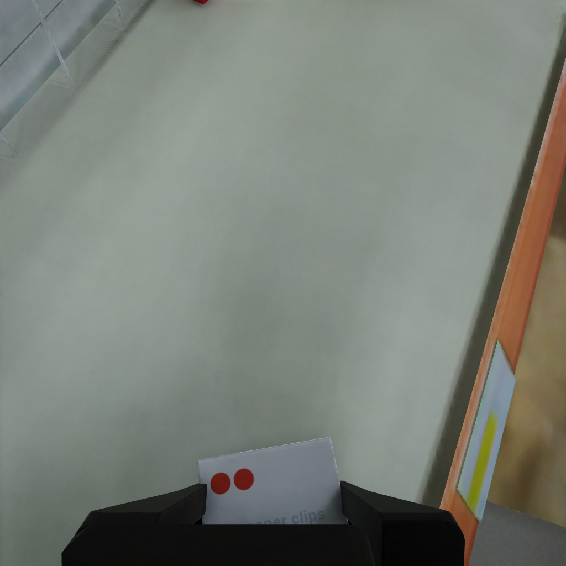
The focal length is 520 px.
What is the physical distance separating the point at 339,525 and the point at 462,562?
33 millimetres

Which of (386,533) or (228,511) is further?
(228,511)

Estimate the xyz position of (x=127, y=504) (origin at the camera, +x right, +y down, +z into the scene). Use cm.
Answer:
(-4.2, 6.1, 14.2)

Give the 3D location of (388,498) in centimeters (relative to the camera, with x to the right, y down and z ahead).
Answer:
(3.1, 6.3, 15.3)

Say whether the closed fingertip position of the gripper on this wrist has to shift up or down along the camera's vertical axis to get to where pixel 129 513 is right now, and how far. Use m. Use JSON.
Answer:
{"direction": "up", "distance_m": 0.026}

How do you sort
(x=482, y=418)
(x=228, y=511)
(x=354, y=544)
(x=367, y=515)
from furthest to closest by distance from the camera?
(x=482, y=418) → (x=228, y=511) → (x=367, y=515) → (x=354, y=544)

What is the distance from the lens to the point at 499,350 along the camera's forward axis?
0.269 metres

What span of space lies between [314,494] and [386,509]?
57 mm

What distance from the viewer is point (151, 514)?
0.129 meters

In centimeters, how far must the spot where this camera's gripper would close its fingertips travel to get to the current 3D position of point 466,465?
9.7

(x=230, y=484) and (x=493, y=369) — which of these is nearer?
(x=230, y=484)

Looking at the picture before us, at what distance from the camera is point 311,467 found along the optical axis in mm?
191

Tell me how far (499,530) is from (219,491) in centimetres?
98.0

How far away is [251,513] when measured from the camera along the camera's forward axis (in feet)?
0.604

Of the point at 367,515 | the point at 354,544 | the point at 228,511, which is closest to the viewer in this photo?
the point at 354,544

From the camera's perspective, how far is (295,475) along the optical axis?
190 mm

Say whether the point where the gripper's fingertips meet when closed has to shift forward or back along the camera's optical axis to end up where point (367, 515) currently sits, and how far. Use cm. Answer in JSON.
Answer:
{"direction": "back", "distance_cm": 5.9}

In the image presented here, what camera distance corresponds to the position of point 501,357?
0.271m

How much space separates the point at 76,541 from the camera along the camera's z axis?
0.120 meters

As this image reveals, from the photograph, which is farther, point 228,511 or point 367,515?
point 228,511

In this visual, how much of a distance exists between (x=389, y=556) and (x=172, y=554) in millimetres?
53

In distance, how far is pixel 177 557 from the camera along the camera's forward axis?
0.117 m

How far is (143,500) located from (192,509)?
0.021m

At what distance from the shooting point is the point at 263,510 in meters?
0.185

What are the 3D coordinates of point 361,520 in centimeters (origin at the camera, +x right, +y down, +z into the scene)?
(2.3, 6.9, 15.2)

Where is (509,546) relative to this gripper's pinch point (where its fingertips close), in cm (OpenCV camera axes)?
(42.4, 40.4, 76.2)
